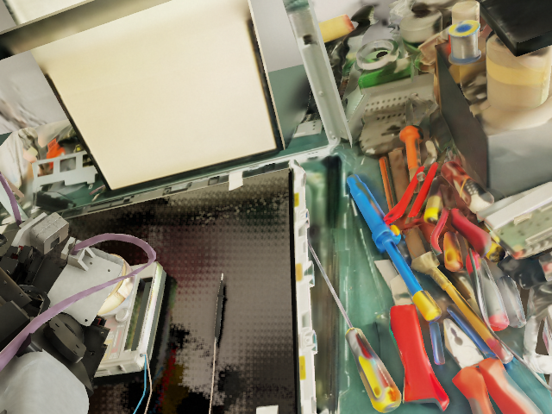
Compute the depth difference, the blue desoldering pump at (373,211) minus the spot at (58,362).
439 millimeters
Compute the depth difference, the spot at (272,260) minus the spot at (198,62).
-229 millimeters
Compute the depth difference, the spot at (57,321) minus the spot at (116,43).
-544 millimeters
